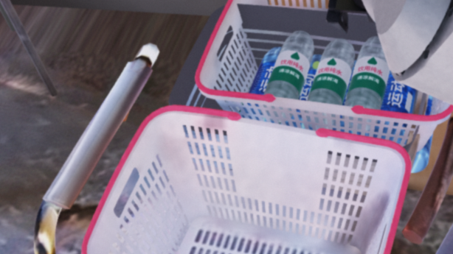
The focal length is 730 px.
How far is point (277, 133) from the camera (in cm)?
115.4
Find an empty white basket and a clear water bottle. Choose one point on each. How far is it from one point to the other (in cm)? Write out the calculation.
Empty white basket: pixel (263, 175), depth ≈ 122.6 cm
Clear water bottle: pixel (337, 73), depth ≈ 130.7 cm
Offset in the image plane ≈ 22.1 cm
Depth offset = 130.7 − 122.6 = 8.1 cm
Total distance = √(offset in the image plane² + depth offset²) = √(22.1² + 8.1²) = 23.5 cm
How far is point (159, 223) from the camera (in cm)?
125.3
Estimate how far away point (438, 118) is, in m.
1.14
